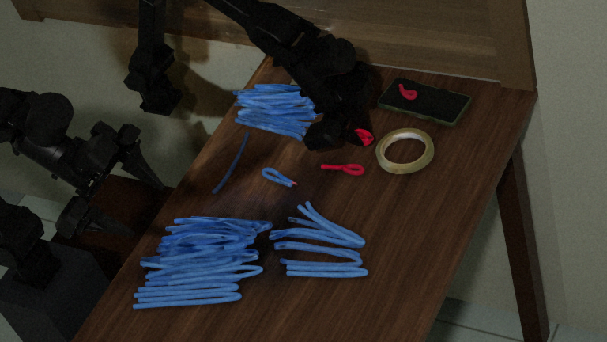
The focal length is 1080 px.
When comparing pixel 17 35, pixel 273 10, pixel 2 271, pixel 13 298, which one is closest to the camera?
pixel 273 10

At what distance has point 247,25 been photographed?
1.775 meters

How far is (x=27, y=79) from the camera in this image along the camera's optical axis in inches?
106.94

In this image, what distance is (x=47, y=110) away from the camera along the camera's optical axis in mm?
1462

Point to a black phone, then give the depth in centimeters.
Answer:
(439,109), 193.7 centimeters

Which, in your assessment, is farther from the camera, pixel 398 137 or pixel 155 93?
pixel 155 93

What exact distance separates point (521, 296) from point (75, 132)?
122.9cm

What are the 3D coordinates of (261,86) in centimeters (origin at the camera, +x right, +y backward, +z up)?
(-8.2, -210.2, 16.4)

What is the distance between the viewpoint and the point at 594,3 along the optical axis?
1728mm

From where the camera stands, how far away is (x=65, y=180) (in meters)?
1.544

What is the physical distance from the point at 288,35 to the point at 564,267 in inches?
35.43

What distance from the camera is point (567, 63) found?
1.851m

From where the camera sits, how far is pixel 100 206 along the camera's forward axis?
8.083ft

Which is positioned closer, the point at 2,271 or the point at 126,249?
the point at 126,249

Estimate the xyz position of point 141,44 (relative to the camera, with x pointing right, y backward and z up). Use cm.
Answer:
(-30.2, -200.2, 23.4)

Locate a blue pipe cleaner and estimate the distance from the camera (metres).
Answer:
(273, 129), 2.015 metres

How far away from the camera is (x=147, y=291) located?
71.94 inches

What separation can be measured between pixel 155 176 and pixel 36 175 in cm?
160.9

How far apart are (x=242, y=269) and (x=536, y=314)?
0.828m
